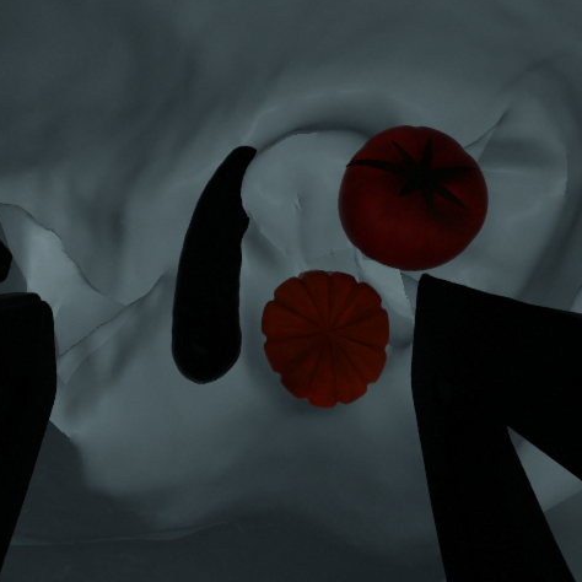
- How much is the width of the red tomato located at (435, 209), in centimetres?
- Somewhere near 7.4 centimetres.
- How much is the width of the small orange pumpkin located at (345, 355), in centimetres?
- Somewhere near 6.1 centimetres.
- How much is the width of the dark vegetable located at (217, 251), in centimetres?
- Somewhere near 3.4 centimetres.
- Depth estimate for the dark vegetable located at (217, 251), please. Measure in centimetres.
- Roughly 33.5 centimetres.
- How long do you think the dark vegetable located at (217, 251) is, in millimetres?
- Best guess, 122 millimetres.
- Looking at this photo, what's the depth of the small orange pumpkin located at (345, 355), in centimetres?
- Roughly 30.1 centimetres.
